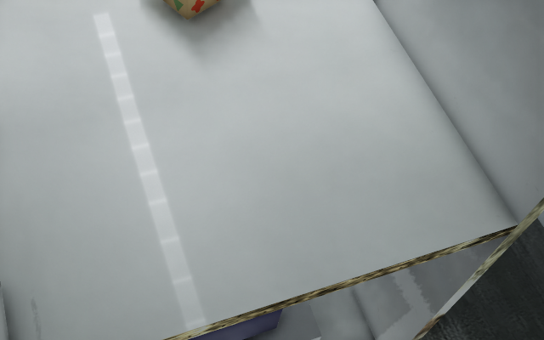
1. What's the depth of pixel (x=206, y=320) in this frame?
Approx. 31.0 centimetres.
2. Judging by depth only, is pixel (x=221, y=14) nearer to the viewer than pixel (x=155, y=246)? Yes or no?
No.
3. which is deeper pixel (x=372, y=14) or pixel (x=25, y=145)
Pixel (x=372, y=14).
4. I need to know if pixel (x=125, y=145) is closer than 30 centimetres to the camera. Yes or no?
No.
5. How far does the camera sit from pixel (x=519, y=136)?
Approx. 34.0 centimetres.
